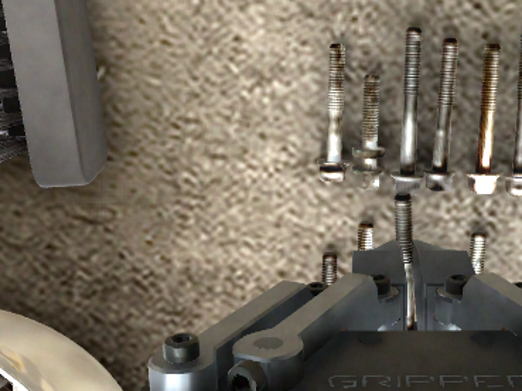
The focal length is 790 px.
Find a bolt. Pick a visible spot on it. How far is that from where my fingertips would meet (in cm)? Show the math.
Where the fingertips would meet: at (403, 243), depth ≈ 23.6 cm
Bolt: at (338, 172), depth ≈ 25.0 cm
Ahead = object depth - fingertip depth = 25.0 - 23.6 = 1.4 cm
Right of the fingertips ≈ -2.0 cm
Down from the fingertips ≈ -2.1 cm
Total distance = sqrt(ahead^2 + right^2 + down^2) = sqrt(1.4^2 + (-2.0)^2 + (-2.1)^2) = 3.2 cm
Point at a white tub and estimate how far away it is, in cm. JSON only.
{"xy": [41, 363], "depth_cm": 20.9}
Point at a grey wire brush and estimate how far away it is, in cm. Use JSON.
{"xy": [54, 82], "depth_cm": 21.8}
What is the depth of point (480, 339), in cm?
14.0
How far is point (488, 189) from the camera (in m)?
0.249
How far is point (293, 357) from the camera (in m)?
0.121
